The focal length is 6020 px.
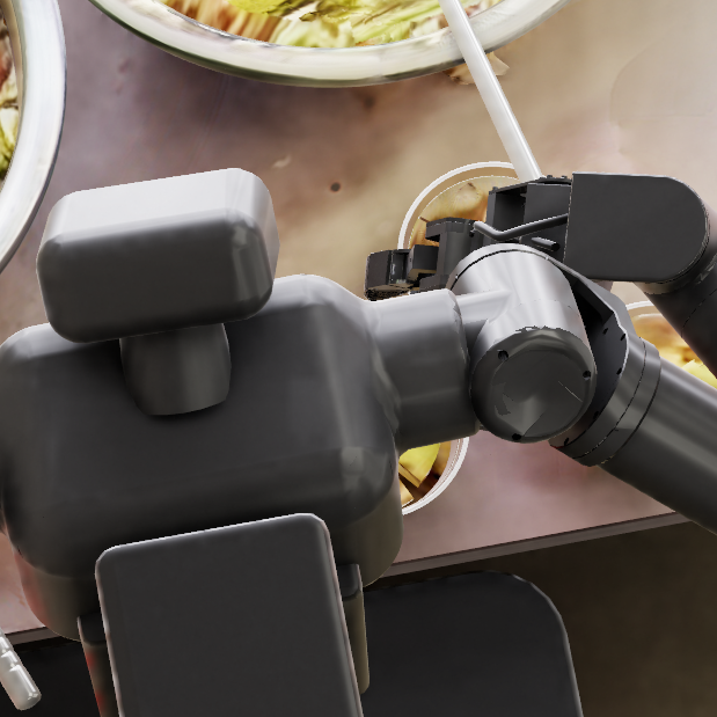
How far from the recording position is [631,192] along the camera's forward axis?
418.7cm

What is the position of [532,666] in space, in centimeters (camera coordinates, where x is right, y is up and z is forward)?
(14.7, -26.0, 508.6)

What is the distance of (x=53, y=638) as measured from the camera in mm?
5380

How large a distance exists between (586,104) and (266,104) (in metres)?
0.252

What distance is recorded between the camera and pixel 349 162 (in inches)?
186.39

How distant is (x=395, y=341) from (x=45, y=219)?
834 mm

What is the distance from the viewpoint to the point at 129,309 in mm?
3851

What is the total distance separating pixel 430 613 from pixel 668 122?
57.2 centimetres

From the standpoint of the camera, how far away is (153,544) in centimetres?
378.4

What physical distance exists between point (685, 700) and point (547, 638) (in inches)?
11.57

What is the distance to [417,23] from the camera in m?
4.629

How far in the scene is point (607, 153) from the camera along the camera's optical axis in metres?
4.731

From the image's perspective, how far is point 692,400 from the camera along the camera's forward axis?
399.8cm

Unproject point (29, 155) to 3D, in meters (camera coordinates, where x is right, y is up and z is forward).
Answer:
(-0.250, 0.154, 4.573)

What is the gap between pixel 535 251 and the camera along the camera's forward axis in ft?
13.236

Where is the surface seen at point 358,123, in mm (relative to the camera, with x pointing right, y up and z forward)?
(0, 185, 4744)
